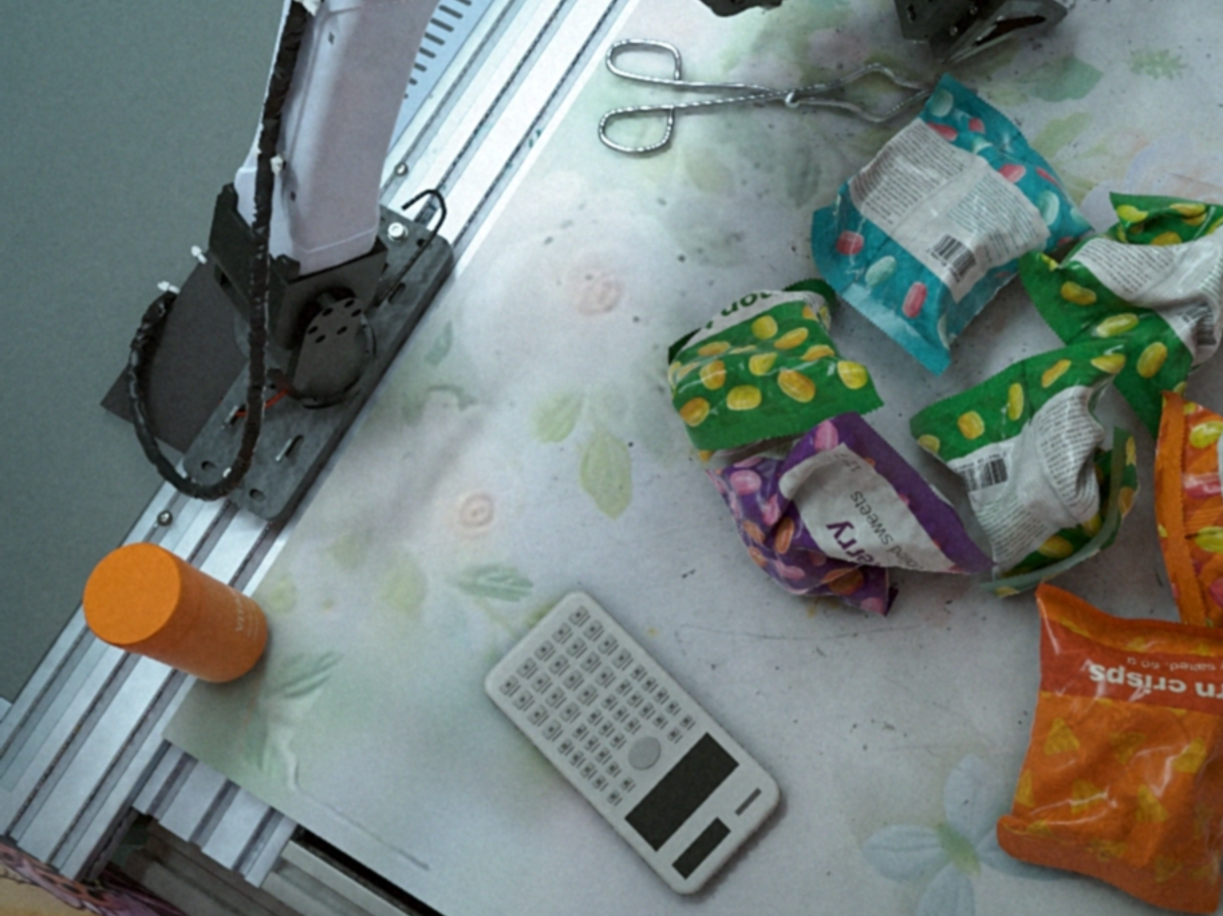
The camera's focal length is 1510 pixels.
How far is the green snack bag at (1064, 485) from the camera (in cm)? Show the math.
True size ≈ 11.5 cm
Edges: (1010, 365), (1095, 552)
Size in the image = √((1095 − 1010)² + (552 − 365)²) = 205 px
Depth = focal length × true size / size in the image = 1510 × 11.5 / 205 = 84.7 cm
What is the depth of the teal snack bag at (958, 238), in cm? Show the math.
True size ≈ 10.7 cm
Edges: (873, 158), (1005, 283)
Size in the image = √((1005 − 873)² + (283 − 158)²) = 182 px
Depth = focal length × true size / size in the image = 1510 × 10.7 / 182 = 88.8 cm
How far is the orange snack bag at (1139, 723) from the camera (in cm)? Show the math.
True size ≈ 13.7 cm
Edges: (1108, 882), (1160, 620)
Size in the image = √((1160 − 1108)² + (882 − 620)²) = 267 px
Depth = focal length × true size / size in the image = 1510 × 13.7 / 267 = 77.5 cm
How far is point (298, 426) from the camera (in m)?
0.89
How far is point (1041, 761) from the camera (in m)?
0.79
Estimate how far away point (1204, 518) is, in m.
0.80
